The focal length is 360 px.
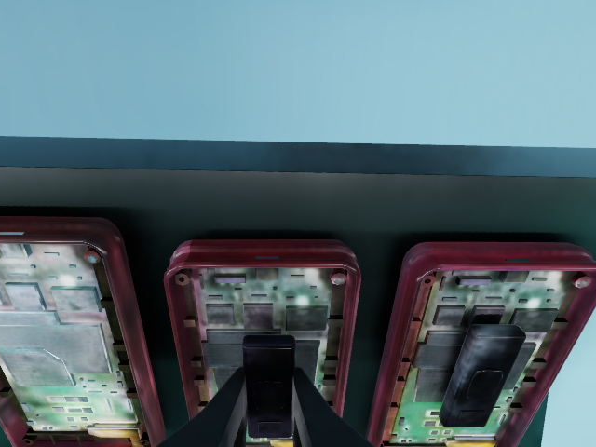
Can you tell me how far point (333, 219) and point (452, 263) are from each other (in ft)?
0.117

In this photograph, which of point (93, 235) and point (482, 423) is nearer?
point (93, 235)

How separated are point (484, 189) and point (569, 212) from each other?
0.029 meters

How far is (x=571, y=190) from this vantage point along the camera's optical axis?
0.111 metres

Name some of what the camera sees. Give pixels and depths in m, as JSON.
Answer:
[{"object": "dark rectangular block", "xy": [269, 368], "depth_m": 0.107}]

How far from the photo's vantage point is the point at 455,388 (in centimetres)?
12.2

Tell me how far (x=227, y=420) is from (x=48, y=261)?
6.9cm

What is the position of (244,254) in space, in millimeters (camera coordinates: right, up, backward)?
(-16, -9, -104)

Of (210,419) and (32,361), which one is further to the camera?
(32,361)

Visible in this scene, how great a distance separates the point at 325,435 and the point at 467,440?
0.110 metres

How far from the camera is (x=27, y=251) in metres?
0.096

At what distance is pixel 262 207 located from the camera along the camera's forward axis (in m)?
0.108

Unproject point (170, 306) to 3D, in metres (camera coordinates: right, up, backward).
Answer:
(-0.038, -0.025, -0.105)

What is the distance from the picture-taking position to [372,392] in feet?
0.497

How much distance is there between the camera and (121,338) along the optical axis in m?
0.117

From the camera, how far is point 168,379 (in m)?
0.142

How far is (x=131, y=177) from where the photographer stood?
0.330 feet

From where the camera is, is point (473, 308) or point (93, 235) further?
point (473, 308)
